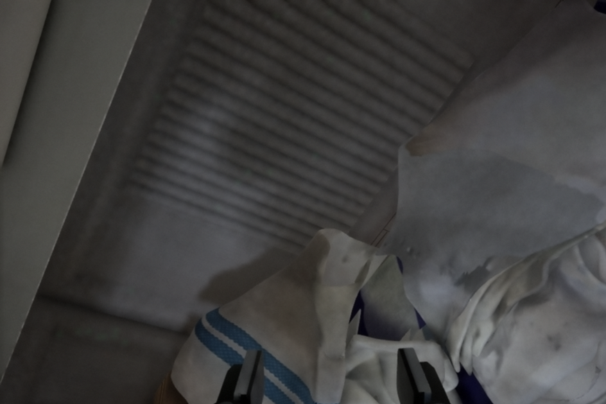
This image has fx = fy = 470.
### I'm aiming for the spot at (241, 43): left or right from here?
Compared with the jaws, the spot at (241, 43) is off to the left.

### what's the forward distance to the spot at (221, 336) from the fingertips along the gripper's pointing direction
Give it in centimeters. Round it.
To be level with the spot at (221, 336), the gripper must still advance 11 cm.

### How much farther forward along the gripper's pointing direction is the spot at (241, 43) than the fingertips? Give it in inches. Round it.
The spot at (241, 43) lies ahead of the gripper tips, along the gripper axis, by 5 in.

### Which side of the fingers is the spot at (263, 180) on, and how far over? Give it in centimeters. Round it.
The lateral shift required before the jaws line up with the spot at (263, 180) is 5 cm left.

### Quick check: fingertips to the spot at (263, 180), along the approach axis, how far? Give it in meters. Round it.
The along-axis distance from the fingertips to the spot at (263, 180) works out to 0.16 m.

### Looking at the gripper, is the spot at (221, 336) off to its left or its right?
For alignment with the spot at (221, 336), the direction of travel is left.

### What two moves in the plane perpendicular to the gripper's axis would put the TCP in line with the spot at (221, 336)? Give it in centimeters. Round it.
The in-plane displacement from the gripper axis to the spot at (221, 336) amounts to 8 cm left and 4 cm down.

